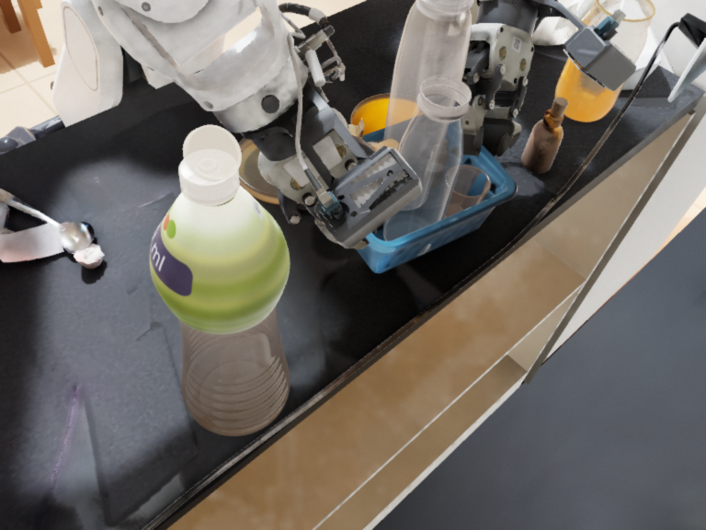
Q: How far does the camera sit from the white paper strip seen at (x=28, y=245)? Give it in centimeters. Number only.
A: 60
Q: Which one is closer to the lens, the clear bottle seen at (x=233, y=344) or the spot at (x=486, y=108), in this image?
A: clear bottle seen at (x=233, y=344)
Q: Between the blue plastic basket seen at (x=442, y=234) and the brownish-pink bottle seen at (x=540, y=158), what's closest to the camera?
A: blue plastic basket
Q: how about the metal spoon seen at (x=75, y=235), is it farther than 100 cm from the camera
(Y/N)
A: N
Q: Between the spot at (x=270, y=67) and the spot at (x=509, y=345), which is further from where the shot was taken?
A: spot at (x=509, y=345)
